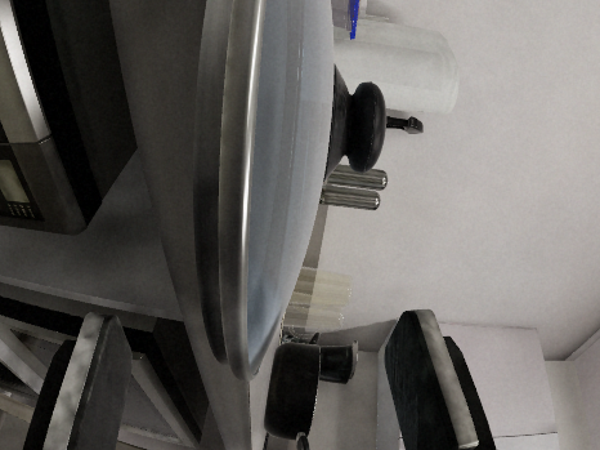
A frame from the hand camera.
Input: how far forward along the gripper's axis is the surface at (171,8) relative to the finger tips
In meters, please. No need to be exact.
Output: roughly 0.06 m
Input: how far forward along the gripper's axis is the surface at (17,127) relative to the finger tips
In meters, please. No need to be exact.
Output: roughly 0.14 m
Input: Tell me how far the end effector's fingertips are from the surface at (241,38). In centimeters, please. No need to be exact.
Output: roughly 6 cm
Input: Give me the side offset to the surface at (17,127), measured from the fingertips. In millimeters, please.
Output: left: 149 mm
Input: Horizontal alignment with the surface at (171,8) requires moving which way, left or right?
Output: left
